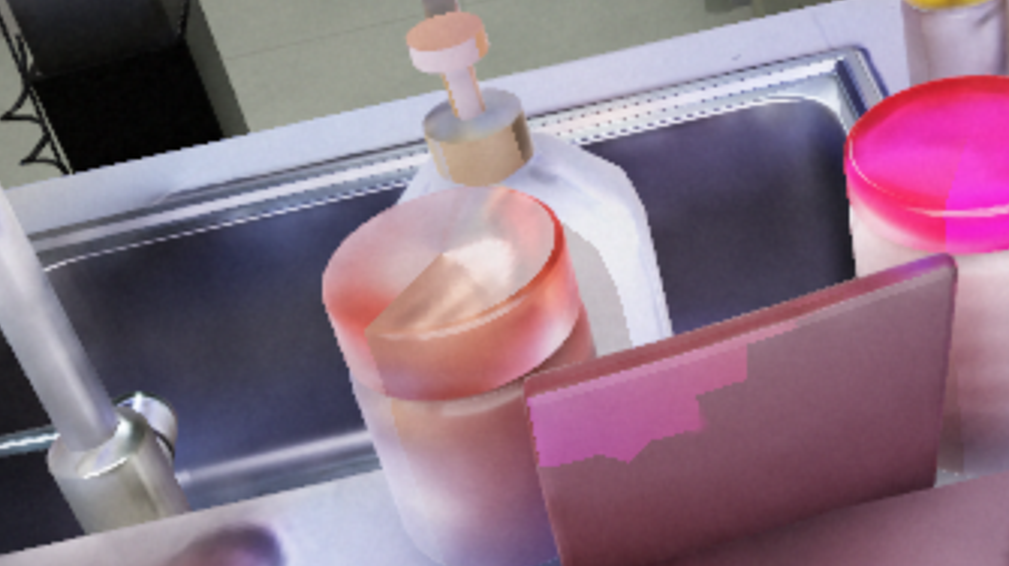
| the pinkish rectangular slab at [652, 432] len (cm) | 12.5 |
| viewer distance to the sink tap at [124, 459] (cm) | 71.4 |
